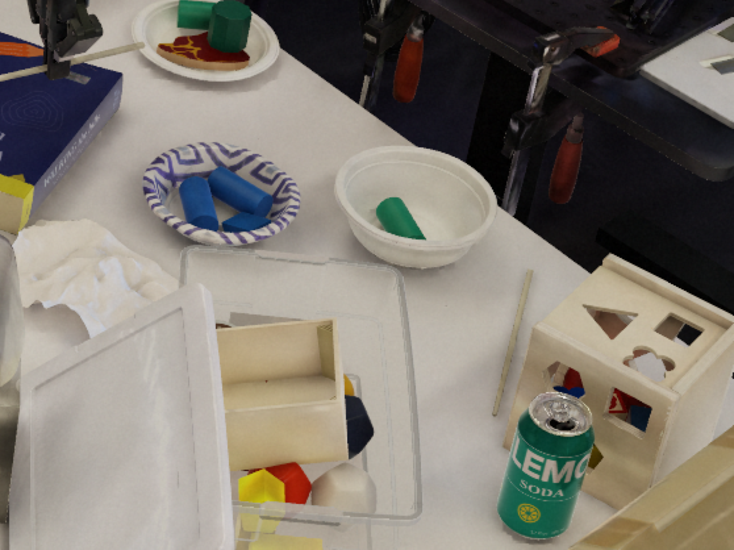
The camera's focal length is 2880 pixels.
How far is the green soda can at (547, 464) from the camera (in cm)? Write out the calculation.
Physical size ~ 12.8 cm
Edges: (528, 537), (566, 393)
Size in pixels = sqrt((566 - 528)**2 + (537 - 393)**2) = 149 px
Depth = focal length * physical size / size in pixels = 2880 * 12.8 / 149 = 247.4 cm
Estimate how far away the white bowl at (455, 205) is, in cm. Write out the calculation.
Physical size ~ 15.2 cm
Edges: (341, 207), (496, 207)
Size in pixels = 496 - 341 = 155 px
Depth = focal length * physical size / size in pixels = 2880 * 15.2 / 155 = 282.4 cm
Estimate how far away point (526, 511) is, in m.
2.421
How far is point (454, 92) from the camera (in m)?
4.332
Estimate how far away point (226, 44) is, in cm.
293.4
